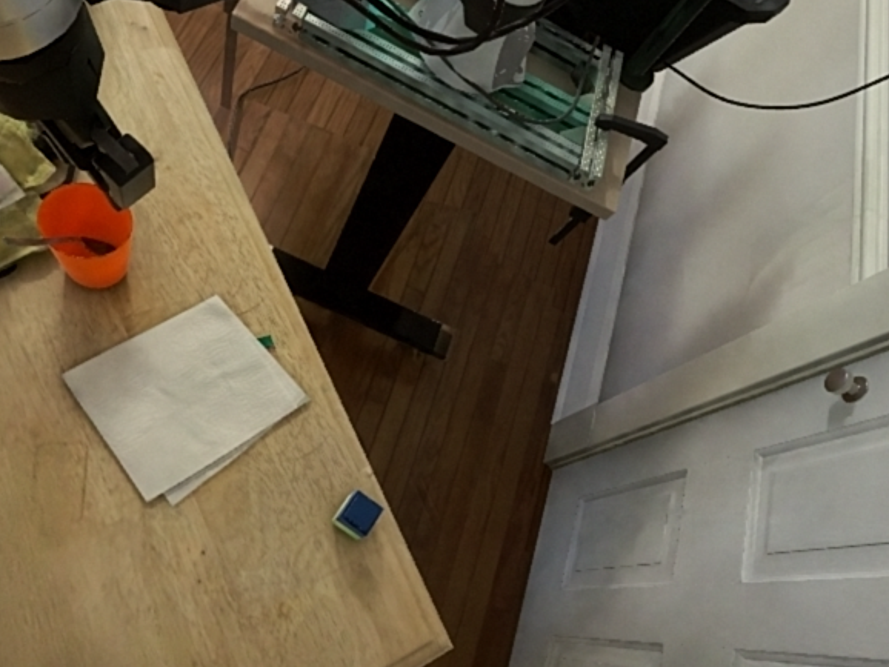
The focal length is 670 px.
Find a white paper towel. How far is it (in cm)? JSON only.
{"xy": [234, 391], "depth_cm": 67.1}
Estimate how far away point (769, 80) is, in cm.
159.3
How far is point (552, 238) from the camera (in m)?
1.286
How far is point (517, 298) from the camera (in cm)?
196.9
